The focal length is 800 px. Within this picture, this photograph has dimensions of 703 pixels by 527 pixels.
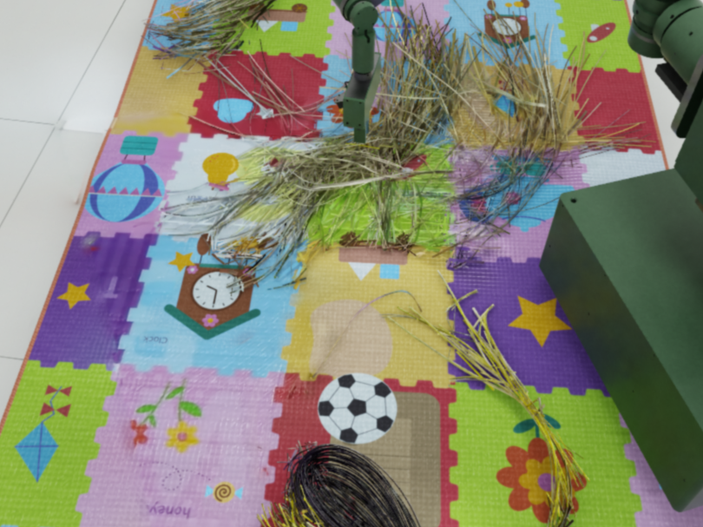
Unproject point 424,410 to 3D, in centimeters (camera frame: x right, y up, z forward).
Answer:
(12.7, -25.4, 137.7)

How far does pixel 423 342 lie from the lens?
57.52 inches

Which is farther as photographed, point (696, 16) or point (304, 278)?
point (304, 278)

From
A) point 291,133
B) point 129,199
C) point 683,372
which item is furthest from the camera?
point 291,133

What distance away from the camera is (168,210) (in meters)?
1.650

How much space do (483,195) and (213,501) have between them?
0.818 meters

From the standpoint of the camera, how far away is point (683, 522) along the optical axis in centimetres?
125.5

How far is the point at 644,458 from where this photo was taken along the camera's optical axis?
1.321 metres

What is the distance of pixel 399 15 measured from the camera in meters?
2.084

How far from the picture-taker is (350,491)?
3.976 feet

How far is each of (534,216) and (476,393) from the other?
1.461 ft

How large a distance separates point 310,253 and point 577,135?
688 millimetres

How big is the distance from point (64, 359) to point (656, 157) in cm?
130.0

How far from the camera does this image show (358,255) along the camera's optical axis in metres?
1.588

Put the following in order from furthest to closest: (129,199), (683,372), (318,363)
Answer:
(129,199), (318,363), (683,372)

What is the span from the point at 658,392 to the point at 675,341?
0.081m

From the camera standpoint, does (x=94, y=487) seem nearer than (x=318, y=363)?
Yes

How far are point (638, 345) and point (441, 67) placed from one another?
967 mm

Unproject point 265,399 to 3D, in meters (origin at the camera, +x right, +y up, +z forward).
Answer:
(-0.150, -0.237, 1.389)

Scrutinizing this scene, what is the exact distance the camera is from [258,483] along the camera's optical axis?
4.248ft

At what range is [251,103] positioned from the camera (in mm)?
1867

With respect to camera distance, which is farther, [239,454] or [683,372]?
[239,454]

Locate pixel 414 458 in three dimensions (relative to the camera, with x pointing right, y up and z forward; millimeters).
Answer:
(105, -324, 1321)
